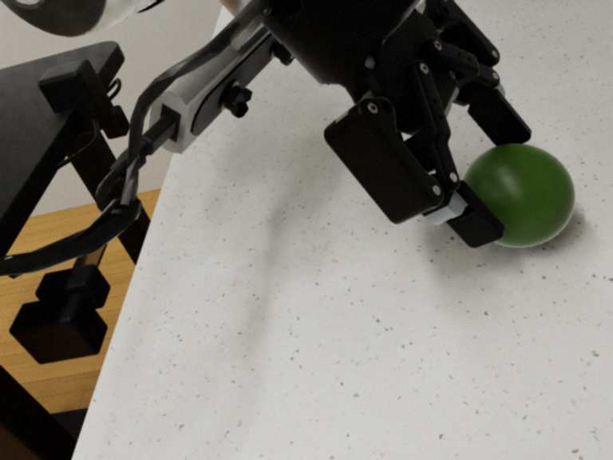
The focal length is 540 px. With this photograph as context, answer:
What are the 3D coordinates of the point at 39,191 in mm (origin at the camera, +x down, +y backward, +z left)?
(-40, -564, 277)

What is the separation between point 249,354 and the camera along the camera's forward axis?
31.2 centimetres

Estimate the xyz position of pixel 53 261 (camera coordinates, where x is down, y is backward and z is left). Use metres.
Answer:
(0.012, -0.213, 0.099)

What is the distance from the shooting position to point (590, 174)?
35.6 cm

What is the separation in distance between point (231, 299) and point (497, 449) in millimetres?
181

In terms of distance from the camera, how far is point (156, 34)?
1.86 meters

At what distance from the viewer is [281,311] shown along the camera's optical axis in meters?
0.33

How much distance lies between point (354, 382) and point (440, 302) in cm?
6.8

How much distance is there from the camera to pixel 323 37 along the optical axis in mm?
255

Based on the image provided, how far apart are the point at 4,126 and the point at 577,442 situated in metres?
0.70

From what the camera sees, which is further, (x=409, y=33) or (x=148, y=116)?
(x=148, y=116)

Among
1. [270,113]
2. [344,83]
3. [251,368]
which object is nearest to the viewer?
[344,83]

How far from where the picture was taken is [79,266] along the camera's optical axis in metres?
0.59

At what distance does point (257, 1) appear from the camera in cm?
24.6

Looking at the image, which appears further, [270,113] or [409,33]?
[270,113]

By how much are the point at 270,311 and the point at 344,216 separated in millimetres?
94

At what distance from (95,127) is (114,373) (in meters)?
0.41

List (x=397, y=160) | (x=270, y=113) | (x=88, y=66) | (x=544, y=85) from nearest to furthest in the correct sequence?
(x=397, y=160), (x=544, y=85), (x=270, y=113), (x=88, y=66)

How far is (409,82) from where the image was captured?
0.27 m

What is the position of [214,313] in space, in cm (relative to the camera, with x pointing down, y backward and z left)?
(5.3, -34.5, 5.9)

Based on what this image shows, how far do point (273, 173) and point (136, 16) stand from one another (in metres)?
1.61

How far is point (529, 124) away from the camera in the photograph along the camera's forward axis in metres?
0.41

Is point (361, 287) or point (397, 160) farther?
point (361, 287)
